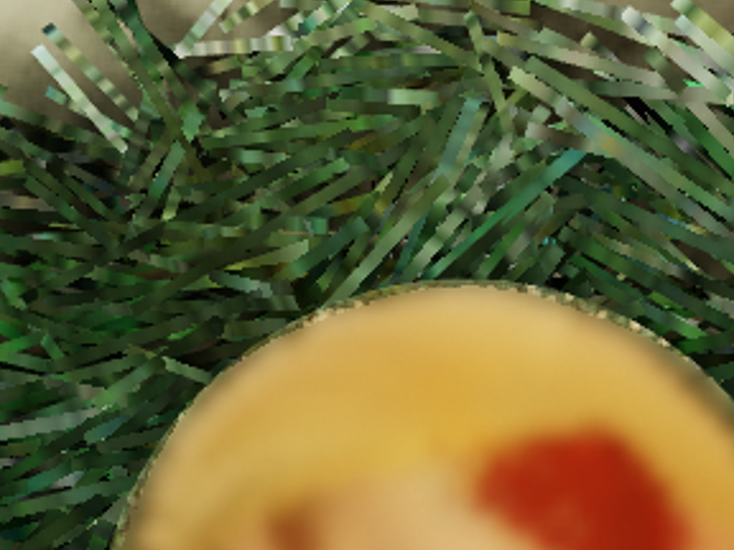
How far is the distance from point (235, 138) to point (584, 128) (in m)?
0.03

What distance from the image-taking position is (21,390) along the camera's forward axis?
0.510 feet

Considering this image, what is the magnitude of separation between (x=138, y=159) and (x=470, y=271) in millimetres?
37

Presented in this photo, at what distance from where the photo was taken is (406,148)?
0.16 metres

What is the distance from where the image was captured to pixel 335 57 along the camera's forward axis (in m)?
0.17

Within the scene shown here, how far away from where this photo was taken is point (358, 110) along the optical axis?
166 millimetres

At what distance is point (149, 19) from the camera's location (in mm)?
175

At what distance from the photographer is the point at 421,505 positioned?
10.7 centimetres

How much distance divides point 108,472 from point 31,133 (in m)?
0.04

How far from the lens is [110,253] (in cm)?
16.6

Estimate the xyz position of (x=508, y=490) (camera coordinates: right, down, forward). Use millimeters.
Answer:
(8, 12, 107)

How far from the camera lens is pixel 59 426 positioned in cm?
15.2

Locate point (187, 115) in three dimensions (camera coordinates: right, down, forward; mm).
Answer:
(-16, -14, 170)

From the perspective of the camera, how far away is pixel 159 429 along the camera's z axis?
14.6 centimetres

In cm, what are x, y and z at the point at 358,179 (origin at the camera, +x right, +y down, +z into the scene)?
(-0.1, -0.8, 15.8)
